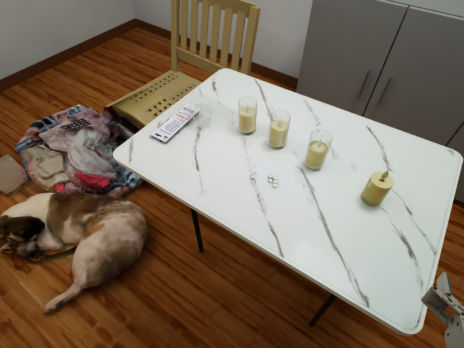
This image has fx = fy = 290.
Q1. checking depth order, the beige chair at pixel [160, 89] or the white battery card pack at pixel [176, 124] nearer the camera? Tell me briefly.
A1. The white battery card pack, I think.

Q2. Looking at this picture, how long is the cream led candle at pixel [315, 159], in cm? Round it. Tell me briefly.
A2. I make the cream led candle at pixel [315, 159] about 11 cm.

Q3. Planning a pinch grasp on the cream led candle at pixel [315, 159]: how wide is it, in cm? Round it. Tell me briefly.
A3. roughly 5 cm

Q4. Estimate depth: the cream led candle at pixel [315, 159]. Answer in cm. Round it. Tell me briefly.
A4. 74 cm or so.

Q5. How far into the scene is the yellow led candle at pixel [372, 196], counting from the camera, in cm? Round it. Tell me briefly.
A5. Approximately 67 cm.

